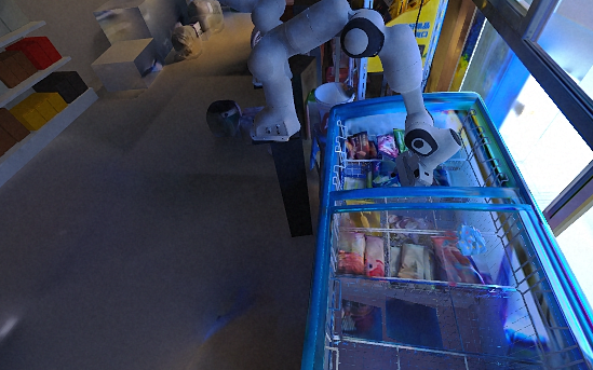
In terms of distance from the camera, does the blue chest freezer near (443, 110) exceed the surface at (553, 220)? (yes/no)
yes
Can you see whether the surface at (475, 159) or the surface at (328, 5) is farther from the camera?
surface at (475, 159)
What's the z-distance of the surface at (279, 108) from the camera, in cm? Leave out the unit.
108
